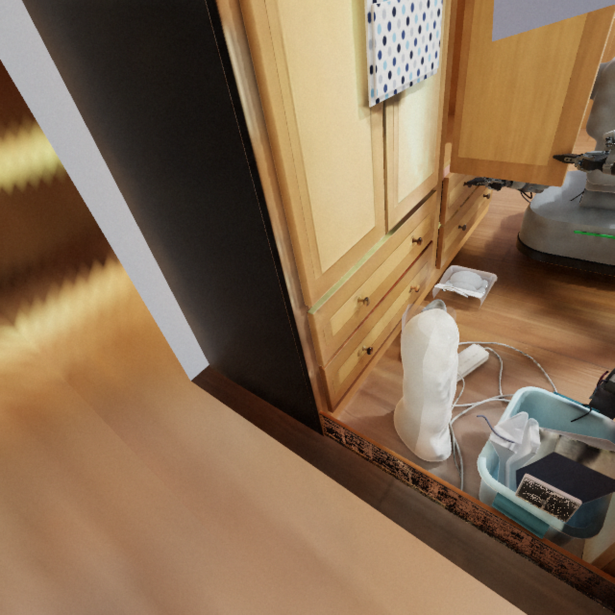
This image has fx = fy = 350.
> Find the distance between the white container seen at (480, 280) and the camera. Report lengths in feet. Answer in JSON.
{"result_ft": 4.9}
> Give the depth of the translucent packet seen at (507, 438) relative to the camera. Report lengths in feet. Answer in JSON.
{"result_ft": 2.6}
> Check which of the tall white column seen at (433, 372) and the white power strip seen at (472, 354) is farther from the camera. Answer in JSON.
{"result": "white power strip"}
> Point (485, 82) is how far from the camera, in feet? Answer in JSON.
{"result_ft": 3.4}
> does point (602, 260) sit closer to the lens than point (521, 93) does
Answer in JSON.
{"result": false}
